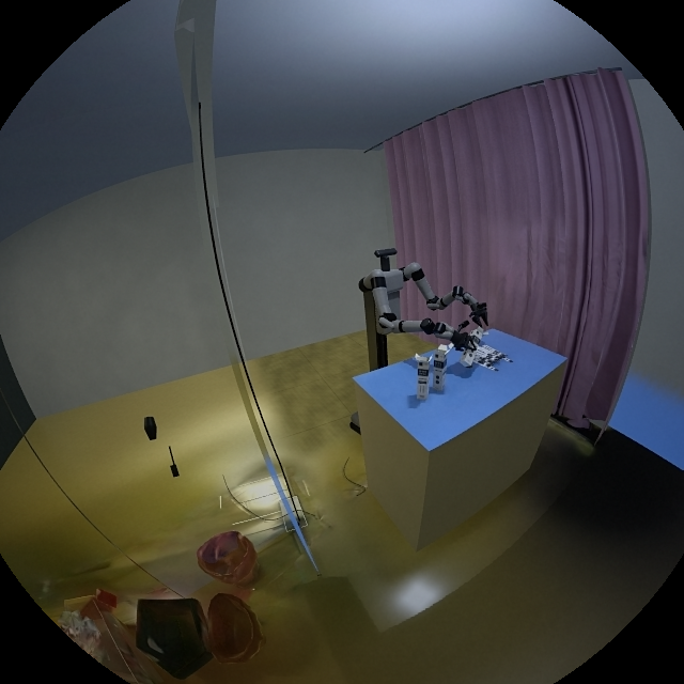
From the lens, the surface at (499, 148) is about 1.70 m away.
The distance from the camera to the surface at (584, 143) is 1.02 m.
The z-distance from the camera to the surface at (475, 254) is 2.42 m.
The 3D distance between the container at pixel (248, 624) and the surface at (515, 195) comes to 3.31 m.
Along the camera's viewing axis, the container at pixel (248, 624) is 0.75 m out.
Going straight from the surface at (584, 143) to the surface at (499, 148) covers 0.81 m.
